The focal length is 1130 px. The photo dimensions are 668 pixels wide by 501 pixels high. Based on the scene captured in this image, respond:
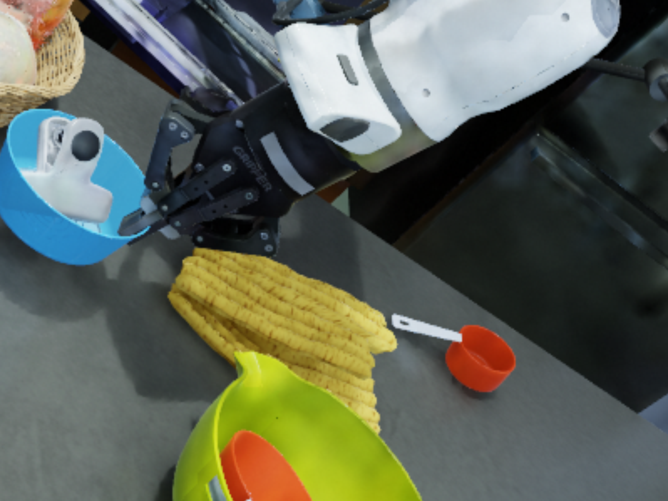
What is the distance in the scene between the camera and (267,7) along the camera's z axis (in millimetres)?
1612

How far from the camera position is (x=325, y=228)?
3.782 feet

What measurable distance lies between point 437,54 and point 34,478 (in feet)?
1.15

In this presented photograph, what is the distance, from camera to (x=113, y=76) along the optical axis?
1.05m

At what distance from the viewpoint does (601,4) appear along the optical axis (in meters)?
0.65

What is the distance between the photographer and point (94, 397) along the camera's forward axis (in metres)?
0.76

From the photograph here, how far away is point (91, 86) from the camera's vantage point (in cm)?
101.6

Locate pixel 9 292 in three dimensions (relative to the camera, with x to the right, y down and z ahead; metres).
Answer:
(-0.225, 0.029, 0.769)

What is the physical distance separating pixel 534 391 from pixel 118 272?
546 millimetres

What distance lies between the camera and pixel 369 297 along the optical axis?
1.12 m

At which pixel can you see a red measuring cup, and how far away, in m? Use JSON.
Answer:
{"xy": [483, 352], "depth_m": 1.171}

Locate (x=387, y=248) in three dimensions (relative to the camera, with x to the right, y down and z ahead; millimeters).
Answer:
(55, -3, 1220)

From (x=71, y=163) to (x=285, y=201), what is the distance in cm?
15.0

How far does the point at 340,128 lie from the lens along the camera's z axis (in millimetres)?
656
